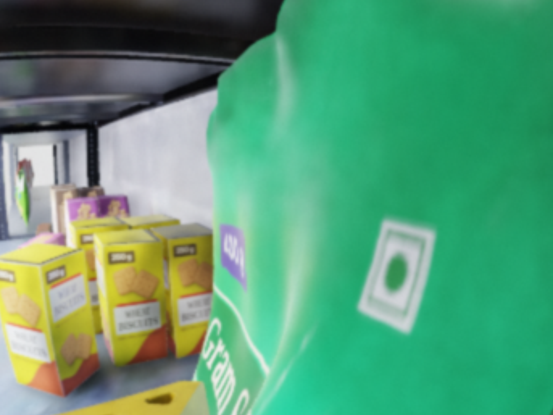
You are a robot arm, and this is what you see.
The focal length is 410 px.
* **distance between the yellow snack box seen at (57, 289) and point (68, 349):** 7.6cm
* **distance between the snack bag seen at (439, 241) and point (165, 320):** 52.1cm
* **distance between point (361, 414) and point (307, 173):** 4.5cm
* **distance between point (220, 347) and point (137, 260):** 35.8cm
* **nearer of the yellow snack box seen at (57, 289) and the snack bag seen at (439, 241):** The snack bag
